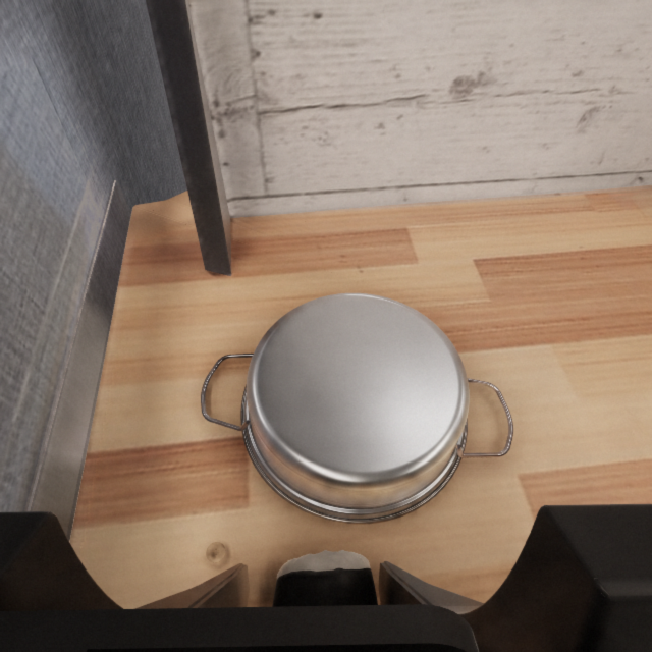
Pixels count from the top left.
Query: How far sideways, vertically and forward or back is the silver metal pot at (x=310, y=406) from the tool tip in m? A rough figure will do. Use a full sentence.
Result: For the tool tip to get to the silver metal pot, move it 0.00 meters to the left, 0.04 meters up and 0.04 meters forward.
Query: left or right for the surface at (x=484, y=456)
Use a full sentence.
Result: Compared with the jaws, the surface at (x=484, y=456) is off to the right.
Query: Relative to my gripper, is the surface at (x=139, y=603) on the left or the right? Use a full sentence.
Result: Aligning the TCP with the surface at (x=139, y=603) requires a shift to the left.
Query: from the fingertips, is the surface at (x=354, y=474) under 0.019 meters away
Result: no
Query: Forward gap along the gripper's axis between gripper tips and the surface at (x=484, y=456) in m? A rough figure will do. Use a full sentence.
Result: In the pointing direction, the distance still to close between the jaws and the surface at (x=484, y=456) is 0.05 meters.
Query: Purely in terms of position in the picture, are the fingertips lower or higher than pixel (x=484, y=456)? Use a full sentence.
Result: In the picture, the fingertips appear lower than pixel (x=484, y=456).
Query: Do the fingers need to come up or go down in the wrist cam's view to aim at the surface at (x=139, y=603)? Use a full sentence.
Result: To face the surface at (x=139, y=603) head-on, the arm should shift in its camera frame down.
